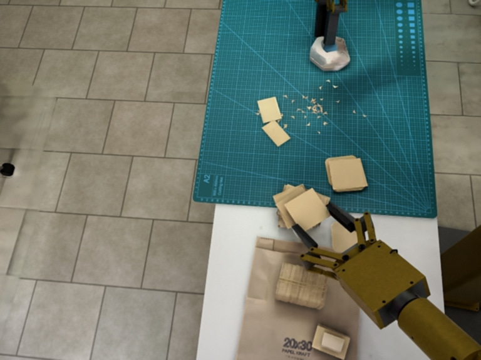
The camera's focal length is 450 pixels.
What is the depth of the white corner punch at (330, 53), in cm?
94.7
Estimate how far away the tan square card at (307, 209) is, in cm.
76.8
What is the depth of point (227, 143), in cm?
90.7
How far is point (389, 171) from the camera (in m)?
0.86
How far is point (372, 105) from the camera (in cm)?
91.9
